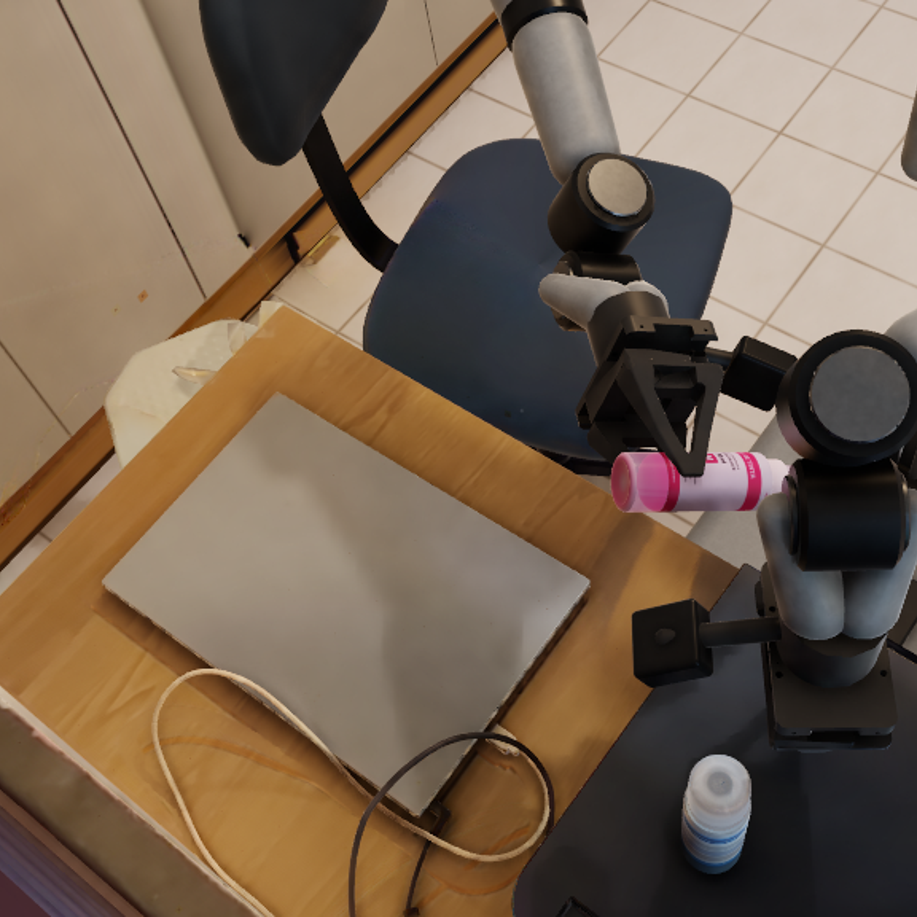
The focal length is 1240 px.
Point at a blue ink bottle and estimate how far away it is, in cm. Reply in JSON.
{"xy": [706, 844], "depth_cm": 70.2}
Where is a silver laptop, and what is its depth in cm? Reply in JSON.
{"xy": [392, 624], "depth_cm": 104.8}
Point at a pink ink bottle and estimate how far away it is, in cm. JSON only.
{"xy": [721, 487], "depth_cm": 76.5}
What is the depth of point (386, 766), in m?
0.985
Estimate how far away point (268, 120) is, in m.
1.361
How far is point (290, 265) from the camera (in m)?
2.352
